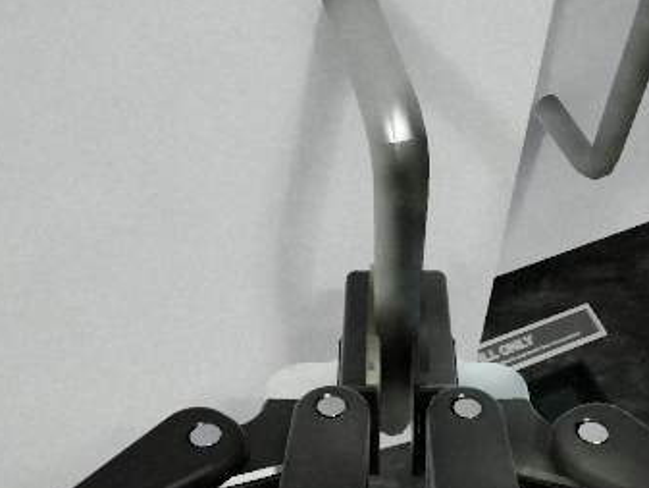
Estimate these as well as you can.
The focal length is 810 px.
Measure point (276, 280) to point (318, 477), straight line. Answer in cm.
7.0
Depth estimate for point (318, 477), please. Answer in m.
0.114
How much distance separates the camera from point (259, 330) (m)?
0.195
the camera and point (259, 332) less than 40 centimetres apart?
yes
